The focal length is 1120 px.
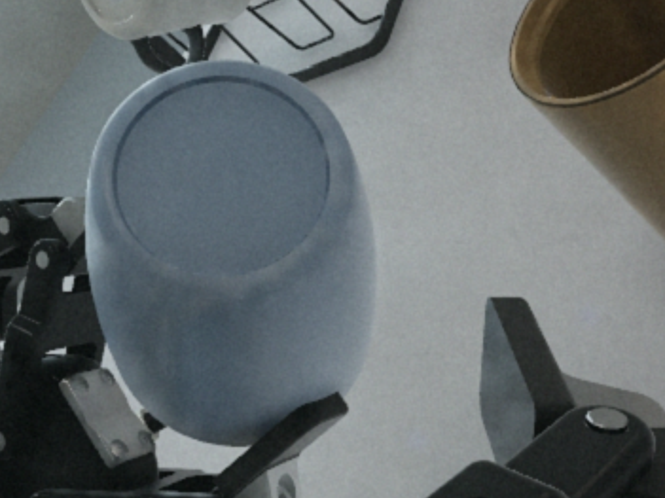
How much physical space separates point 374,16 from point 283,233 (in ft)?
1.794

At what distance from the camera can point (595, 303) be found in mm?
465

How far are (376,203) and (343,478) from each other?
170 mm

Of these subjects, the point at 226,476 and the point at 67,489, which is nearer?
the point at 226,476

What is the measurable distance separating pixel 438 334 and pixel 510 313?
350mm

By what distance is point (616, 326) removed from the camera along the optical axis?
0.451m

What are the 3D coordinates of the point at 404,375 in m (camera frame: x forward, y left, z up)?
(0.523, -0.033, -0.059)

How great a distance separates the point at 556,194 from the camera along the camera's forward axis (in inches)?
20.49

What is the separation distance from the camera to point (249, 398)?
26.8 centimetres

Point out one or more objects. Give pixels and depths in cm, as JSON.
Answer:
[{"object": "blue cup", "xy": [209, 241], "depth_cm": 22.5}]

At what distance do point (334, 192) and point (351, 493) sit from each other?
0.987 feet

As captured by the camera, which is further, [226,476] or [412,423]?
[412,423]

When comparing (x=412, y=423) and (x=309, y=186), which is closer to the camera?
(x=309, y=186)

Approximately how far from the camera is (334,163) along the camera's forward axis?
0.230 meters

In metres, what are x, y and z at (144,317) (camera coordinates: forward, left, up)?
(0.235, 0.040, -0.014)

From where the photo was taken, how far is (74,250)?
1.057ft

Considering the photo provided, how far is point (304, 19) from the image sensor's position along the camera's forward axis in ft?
2.708

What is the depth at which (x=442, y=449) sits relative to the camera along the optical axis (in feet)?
1.572
